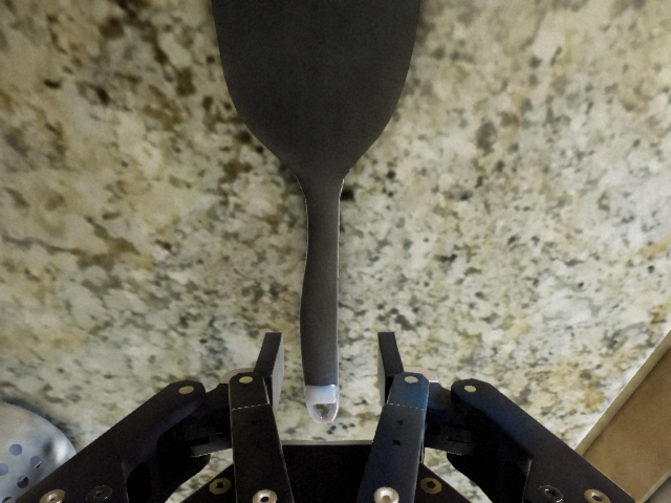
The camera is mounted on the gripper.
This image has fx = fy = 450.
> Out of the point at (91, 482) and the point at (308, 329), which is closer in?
point at (91, 482)
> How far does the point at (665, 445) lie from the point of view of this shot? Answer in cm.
50.3
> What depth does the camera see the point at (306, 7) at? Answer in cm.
20.5
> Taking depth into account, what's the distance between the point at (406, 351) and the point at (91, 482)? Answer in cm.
22.9
